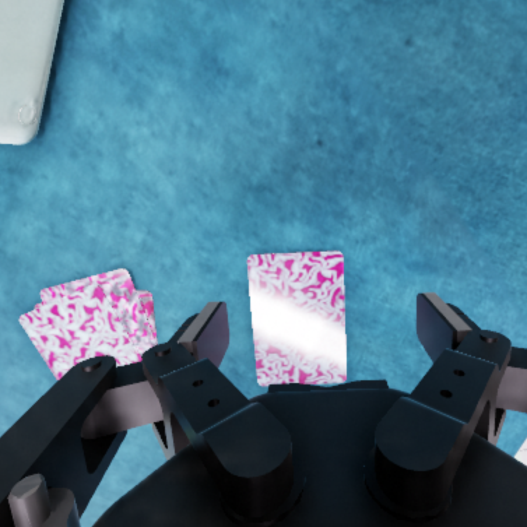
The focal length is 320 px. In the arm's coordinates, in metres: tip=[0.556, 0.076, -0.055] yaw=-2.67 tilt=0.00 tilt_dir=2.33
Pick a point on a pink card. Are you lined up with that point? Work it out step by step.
Pink card: pixel (309, 320)
Going straight down, the gripper lands at: (319, 280)
Error right in the image ≈ -0.006 m
Error up in the image ≈ -0.026 m
Image right, in the arm's axes = (cos(yaw), sin(yaw)) = (cos(-2.67), sin(-2.67)) = (-0.891, -0.454)
Image up, in the arm's axes = (-sin(yaw), cos(yaw)) = (0.454, -0.891)
Move = error right · image right + error up · image up = -0.006 · (-0.891, -0.454) + (-0.026) · (0.454, -0.891) = (-0.006, 0.026) m
Goal = tip + move = (0.556, 0.076) + (-0.006, 0.026) = (0.550, 0.102) m
Length of the move = √((-0.006)² + 0.026²) = 0.027 m
Lined up (within 0.02 m)? 0.027 ≥ 0.02, so no
